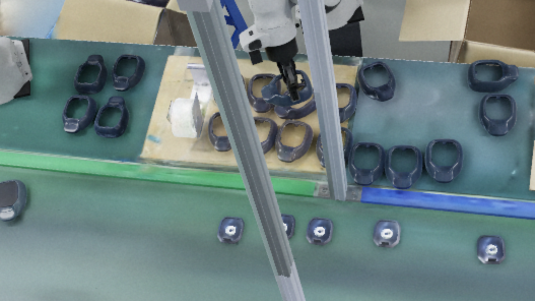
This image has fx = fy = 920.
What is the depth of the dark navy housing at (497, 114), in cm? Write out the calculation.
Actual size ≈ 8.9 cm
Opposite edges: (478, 114), (516, 114)
Size in the image = 516 - 478 = 38 px
Distance = focal length * actual size / size in the image = 920 * 8.9 / 38 = 215.5 cm
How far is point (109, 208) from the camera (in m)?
2.365
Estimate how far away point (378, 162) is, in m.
2.238
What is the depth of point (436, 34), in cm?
242.2
